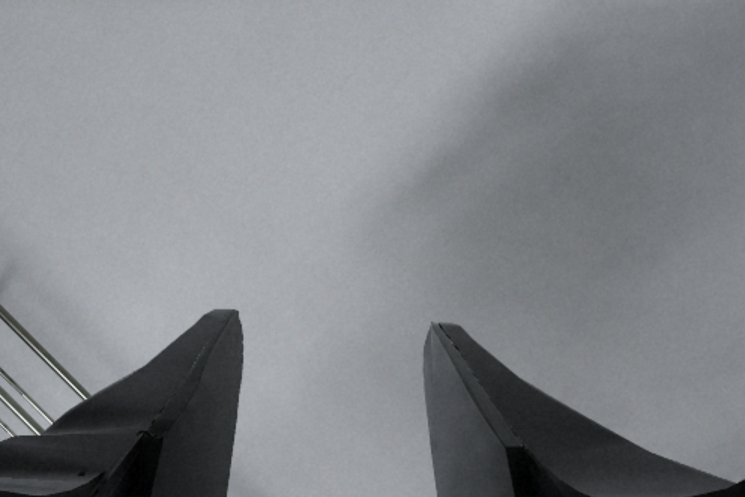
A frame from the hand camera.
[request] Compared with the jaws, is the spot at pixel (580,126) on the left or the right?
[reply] right
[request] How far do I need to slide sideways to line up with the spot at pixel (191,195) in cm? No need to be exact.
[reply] left: 5
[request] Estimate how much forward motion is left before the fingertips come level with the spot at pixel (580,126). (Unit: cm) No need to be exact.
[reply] 8
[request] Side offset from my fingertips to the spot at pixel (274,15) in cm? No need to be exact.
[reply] left: 2
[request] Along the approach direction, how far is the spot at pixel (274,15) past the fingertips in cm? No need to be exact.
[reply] 12
